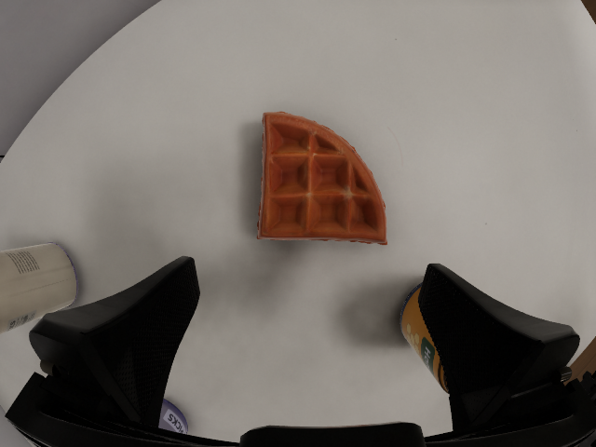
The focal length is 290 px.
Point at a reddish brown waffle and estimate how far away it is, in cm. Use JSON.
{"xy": [340, 206], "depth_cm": 17.8}
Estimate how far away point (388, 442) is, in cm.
2.3
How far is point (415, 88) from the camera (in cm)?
20.0
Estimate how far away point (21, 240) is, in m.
0.211
